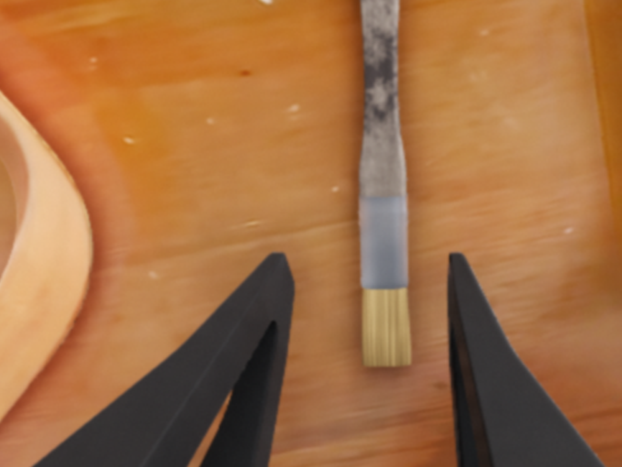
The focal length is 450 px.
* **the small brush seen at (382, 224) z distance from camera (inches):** 4.8
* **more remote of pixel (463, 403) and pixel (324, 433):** pixel (324, 433)
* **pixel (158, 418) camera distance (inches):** 2.8
